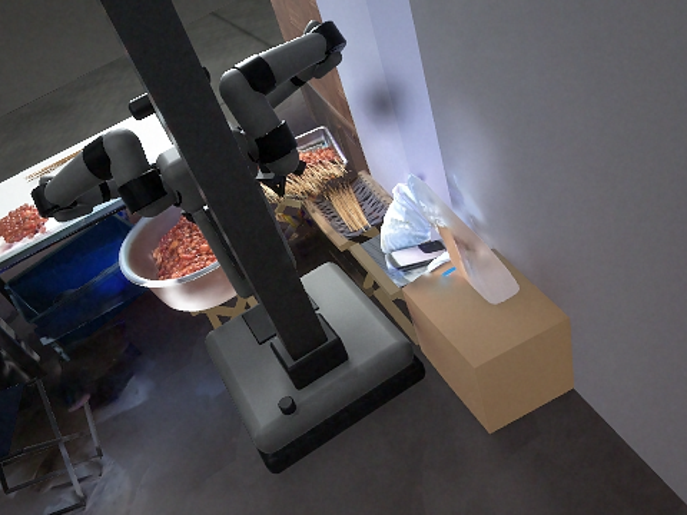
Compute the depth of the brown carton at [525, 374] in camera coordinates. I need it in metres. Leave out the unit.
Answer:
1.45
distance camera the white phone at [400, 256]
I need it in metres. Leave out the unit.
Answer:
1.74
If I'm looking through this camera, how far away is the point at [258, 256], in metres? Leave out the unit.
Answer:
1.31
